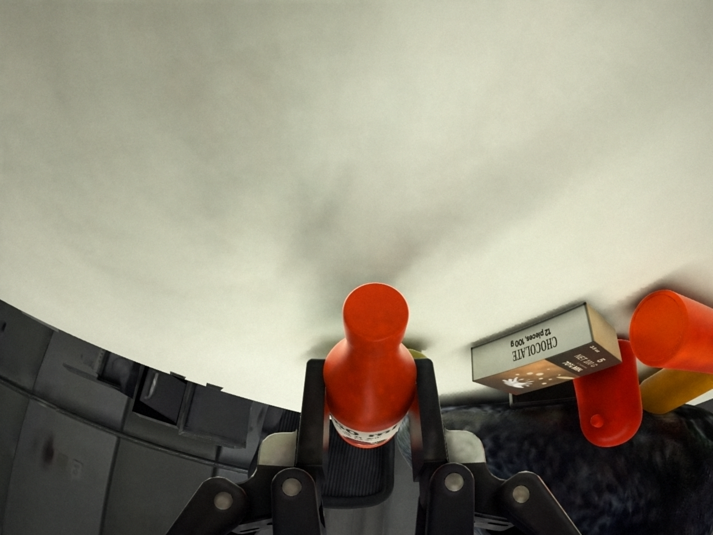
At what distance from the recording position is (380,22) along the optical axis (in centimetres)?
6.7

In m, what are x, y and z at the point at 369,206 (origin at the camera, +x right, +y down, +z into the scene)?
(0.004, -0.020, 0.116)

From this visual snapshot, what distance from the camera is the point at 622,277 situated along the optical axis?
5.16 inches

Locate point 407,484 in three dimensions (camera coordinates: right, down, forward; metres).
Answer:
(0.215, 0.911, 1.340)

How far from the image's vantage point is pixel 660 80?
61mm

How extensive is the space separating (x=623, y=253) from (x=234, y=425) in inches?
65.30

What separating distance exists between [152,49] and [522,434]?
0.987 ft

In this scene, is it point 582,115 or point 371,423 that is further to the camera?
point 371,423

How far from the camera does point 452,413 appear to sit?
0.932 feet

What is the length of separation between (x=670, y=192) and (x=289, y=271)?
15.1cm

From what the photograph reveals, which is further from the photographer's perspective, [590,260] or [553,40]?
[590,260]

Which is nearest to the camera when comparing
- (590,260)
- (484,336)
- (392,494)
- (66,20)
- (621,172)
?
(66,20)

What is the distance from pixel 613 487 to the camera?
6.62 inches

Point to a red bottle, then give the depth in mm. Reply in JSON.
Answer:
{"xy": [372, 370], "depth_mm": 87}

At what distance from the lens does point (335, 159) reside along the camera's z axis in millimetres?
101

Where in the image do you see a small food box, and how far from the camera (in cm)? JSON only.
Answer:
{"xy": [543, 359], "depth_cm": 15.6}

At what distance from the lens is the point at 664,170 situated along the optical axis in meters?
0.083

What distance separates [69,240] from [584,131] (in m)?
0.227

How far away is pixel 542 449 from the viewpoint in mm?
218
